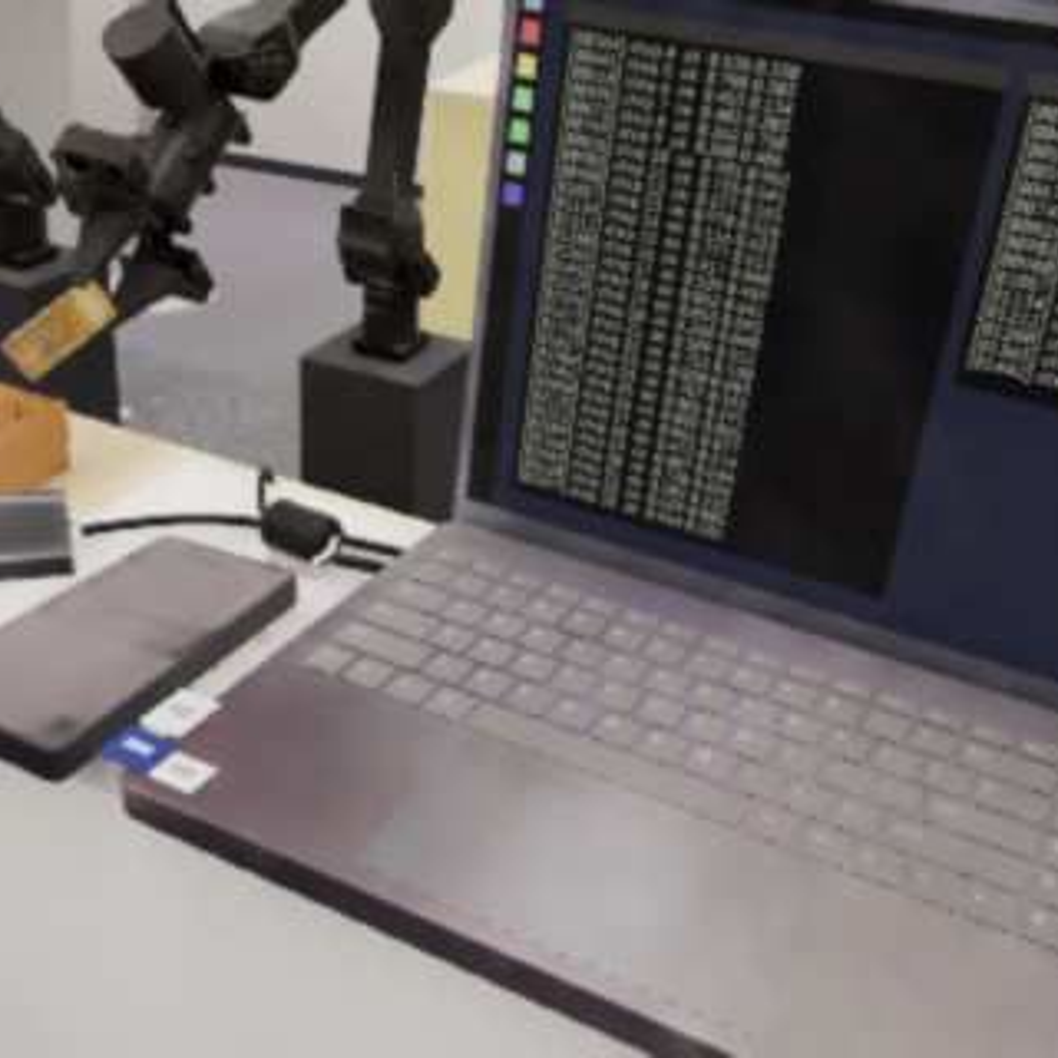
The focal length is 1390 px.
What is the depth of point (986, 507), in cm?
51.4
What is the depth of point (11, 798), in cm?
51.7
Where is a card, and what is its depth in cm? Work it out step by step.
Location: (94, 312)
Edge pixels: (16, 363), (104, 294)
Size in the image = sqrt((104 - 16)**2 + (363 - 294)**2) = 112 px
True size ~ 8.4 cm
Depth = focal length * true size / size in the image = 1390 * 8.4 / 112 = 104.2 cm
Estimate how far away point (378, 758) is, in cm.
46.7
